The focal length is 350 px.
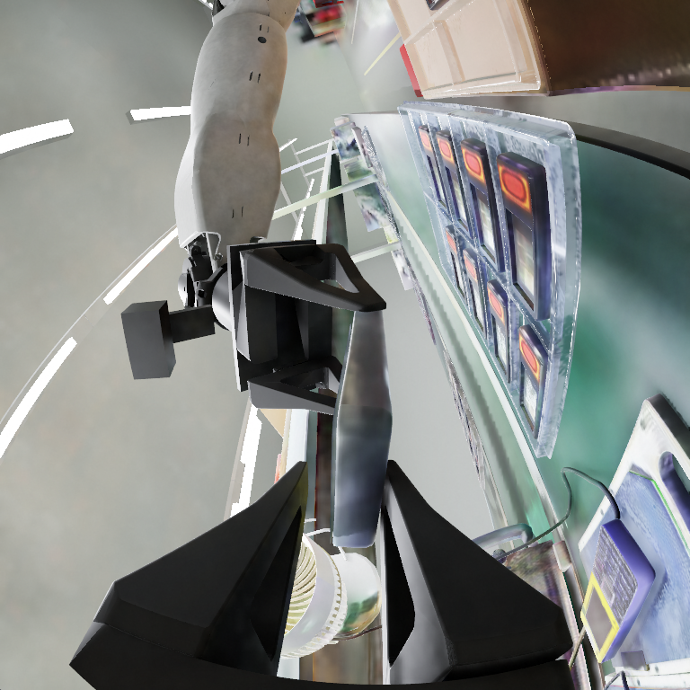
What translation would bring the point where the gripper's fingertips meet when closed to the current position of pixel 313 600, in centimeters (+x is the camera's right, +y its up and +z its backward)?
(-2.8, -18.5, -14.3)

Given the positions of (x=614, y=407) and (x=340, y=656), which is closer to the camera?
(x=614, y=407)

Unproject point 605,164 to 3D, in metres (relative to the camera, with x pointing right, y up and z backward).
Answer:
(0.124, 0.086, -0.118)

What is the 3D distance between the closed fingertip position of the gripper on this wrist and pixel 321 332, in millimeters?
144

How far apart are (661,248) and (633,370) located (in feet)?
0.251

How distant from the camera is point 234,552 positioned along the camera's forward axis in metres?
0.054

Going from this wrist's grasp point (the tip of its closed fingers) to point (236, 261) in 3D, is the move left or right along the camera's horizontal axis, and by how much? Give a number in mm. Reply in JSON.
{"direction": "left", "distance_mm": 68}

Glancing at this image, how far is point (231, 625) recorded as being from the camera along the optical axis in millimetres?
40

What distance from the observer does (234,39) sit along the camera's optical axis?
0.823ft

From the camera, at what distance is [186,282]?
29.0 cm

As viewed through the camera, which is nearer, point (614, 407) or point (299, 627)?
point (614, 407)

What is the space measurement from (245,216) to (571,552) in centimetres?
49.0

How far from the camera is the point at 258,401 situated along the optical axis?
21.4 centimetres

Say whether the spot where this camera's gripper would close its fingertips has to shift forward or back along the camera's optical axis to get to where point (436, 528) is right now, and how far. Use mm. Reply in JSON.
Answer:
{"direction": "back", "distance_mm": 48}

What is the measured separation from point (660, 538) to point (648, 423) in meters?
0.066

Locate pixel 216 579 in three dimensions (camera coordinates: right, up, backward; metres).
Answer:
(-0.021, -0.038, -0.045)

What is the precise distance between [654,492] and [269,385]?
0.230 metres

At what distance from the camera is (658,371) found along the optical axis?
0.124 meters

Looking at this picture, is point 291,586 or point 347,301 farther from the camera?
point 347,301

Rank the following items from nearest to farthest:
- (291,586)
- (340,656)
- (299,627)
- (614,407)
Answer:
(291,586), (614,407), (299,627), (340,656)

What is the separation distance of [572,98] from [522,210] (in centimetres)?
125.9

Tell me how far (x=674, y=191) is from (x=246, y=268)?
0.209m

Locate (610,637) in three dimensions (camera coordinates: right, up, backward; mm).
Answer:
(174, -192, -122)

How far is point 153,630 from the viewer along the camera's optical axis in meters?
0.031

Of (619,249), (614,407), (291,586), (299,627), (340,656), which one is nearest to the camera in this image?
(291,586)

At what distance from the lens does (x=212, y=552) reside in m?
0.052

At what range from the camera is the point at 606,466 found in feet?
0.644
